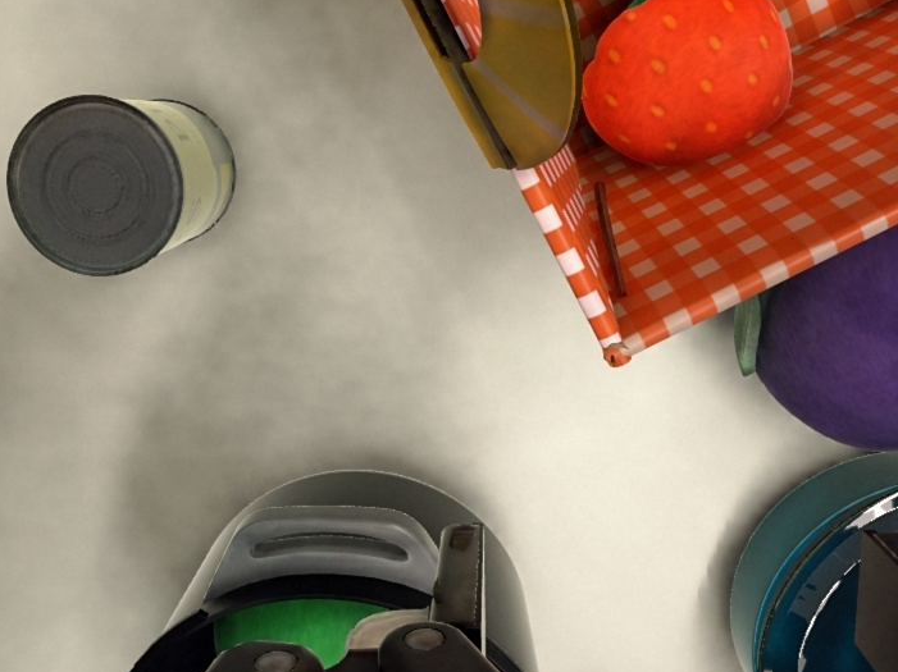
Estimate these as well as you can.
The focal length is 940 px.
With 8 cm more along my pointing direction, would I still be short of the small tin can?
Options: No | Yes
No
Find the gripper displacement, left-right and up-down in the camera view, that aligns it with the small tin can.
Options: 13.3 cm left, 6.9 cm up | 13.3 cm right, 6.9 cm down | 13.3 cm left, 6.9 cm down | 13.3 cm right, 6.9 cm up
13.3 cm left, 6.9 cm up
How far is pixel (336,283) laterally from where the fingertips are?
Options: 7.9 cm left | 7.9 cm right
7.9 cm left
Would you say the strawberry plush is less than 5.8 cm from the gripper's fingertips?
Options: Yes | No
No
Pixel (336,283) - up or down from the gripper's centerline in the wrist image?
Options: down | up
up
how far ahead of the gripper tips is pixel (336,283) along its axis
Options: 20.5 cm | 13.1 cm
13.1 cm
